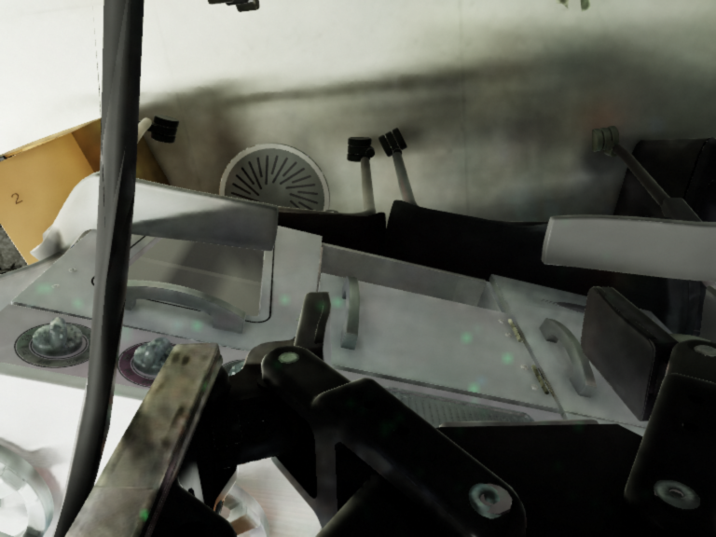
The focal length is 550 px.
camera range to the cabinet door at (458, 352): 56.1 centimeters
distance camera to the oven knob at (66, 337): 41.3 centimeters
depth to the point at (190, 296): 47.9 centimeters
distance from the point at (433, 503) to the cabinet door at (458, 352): 49.7 centimeters
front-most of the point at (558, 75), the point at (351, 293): The point at (351, 293)
